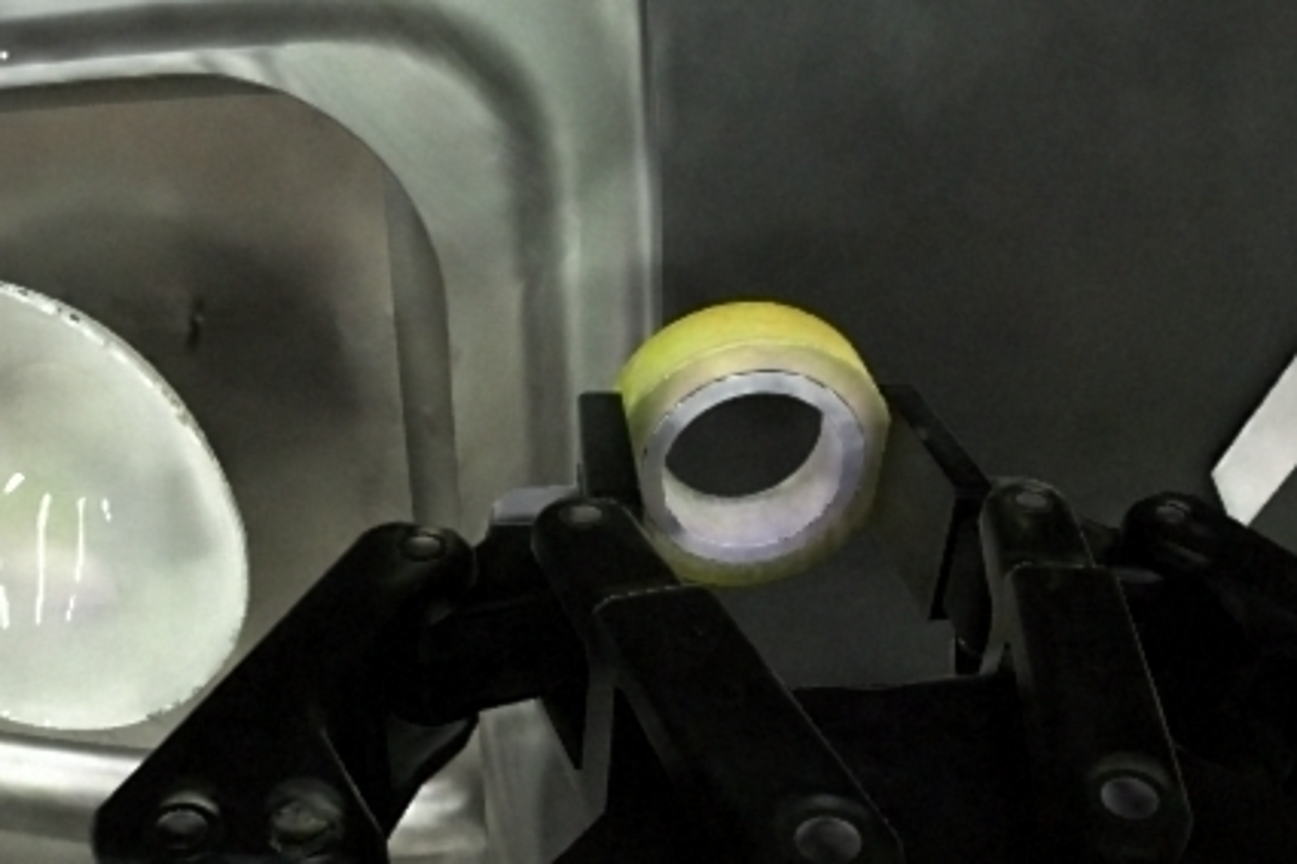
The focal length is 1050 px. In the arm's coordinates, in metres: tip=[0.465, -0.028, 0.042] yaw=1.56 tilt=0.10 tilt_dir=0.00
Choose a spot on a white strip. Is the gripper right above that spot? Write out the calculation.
White strip: pixel (1289, 432)
Going straight down, the gripper lands at: (702, 319)
Error right in the image: about 0.158 m
Error up in the image: about -0.031 m
Image right, in the arm's axes = (cos(yaw), sin(yaw)) = (cos(1.56), sin(1.56)) = (0.011, 1.000)
Image up, in the arm's axes = (-sin(yaw), cos(yaw)) = (-1.000, 0.011)
Move = error right * image right + error up * image up = 0.158 * (0.011, 1.000) + (-0.031) * (-1.000, 0.011) = (0.033, 0.158) m
New position = tip + move = (0.465, -0.028) + (0.033, 0.158) = (0.498, 0.130) m
Distance to move = sqrt(0.033^2 + 0.158^2) = 0.161 m
Lined up (within 0.02 m)? 0.161 >= 0.02, so no
